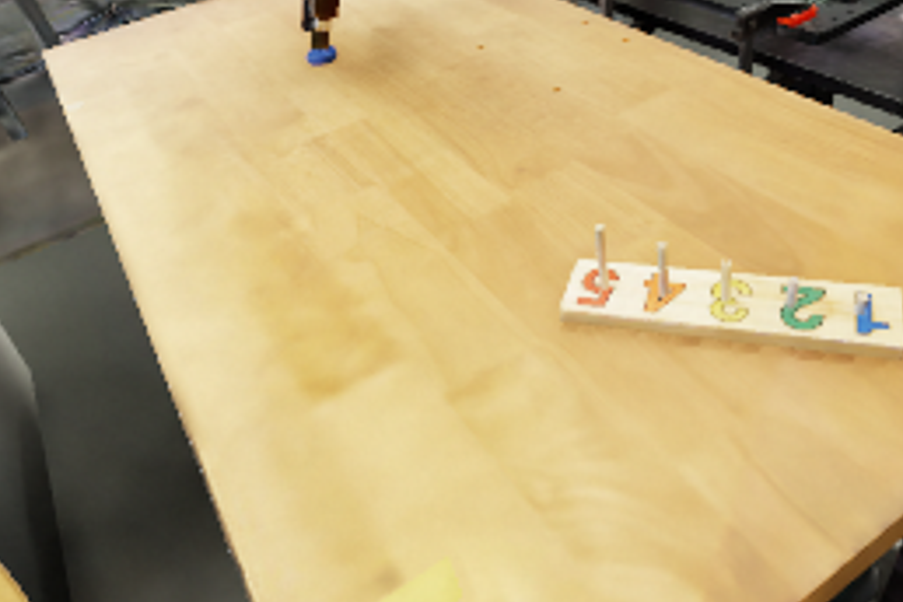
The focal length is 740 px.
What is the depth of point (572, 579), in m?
0.37
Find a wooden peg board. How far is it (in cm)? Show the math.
Position in the image: (607, 299)
Endpoints: (574, 272), (902, 313)
Apparent size = √((902 - 574)² + (313 - 272)²) = 331 px
Physical size ≈ 21.3 cm
Distance = focal length × physical size / apparent size = 740 × 21.3 / 331 = 47.6 cm
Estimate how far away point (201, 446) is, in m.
0.47
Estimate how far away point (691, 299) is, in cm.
49.4
